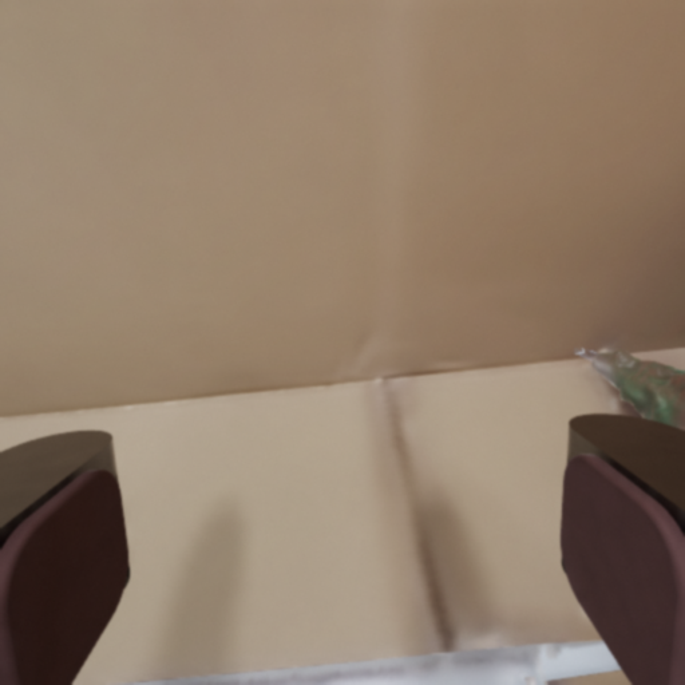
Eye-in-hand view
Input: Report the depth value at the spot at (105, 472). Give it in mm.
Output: 74 mm.
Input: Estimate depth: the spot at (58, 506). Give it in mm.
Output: 61 mm.
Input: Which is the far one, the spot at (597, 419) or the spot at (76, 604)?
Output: The spot at (597, 419).
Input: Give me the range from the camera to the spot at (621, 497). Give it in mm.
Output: 60 mm.
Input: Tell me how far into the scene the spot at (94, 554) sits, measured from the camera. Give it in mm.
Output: 69 mm.
